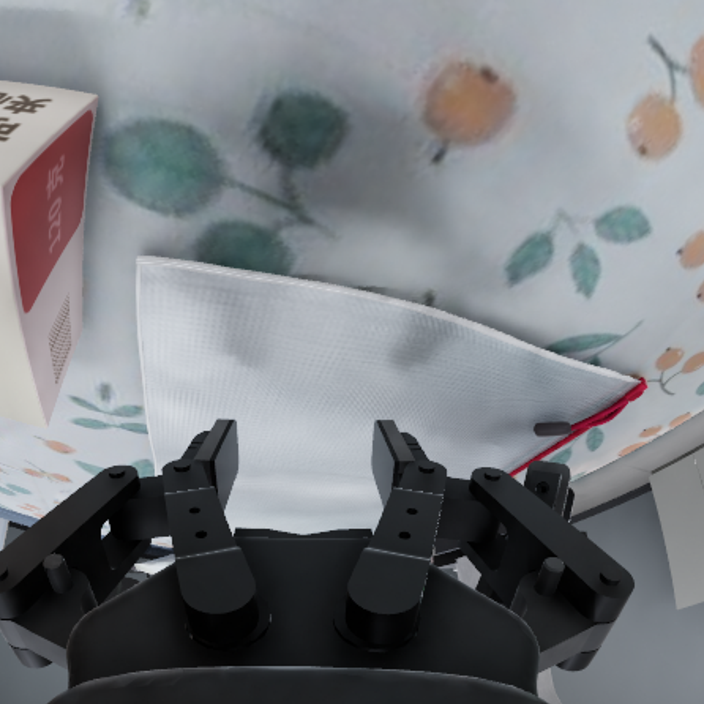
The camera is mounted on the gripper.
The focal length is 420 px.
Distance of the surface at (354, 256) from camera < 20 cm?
Yes.
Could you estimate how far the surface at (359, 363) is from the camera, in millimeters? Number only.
168
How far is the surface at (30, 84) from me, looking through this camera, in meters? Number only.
0.067
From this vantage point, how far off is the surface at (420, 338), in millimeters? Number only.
158
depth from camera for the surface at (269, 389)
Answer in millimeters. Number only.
180
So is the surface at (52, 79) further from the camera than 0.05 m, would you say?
Yes.
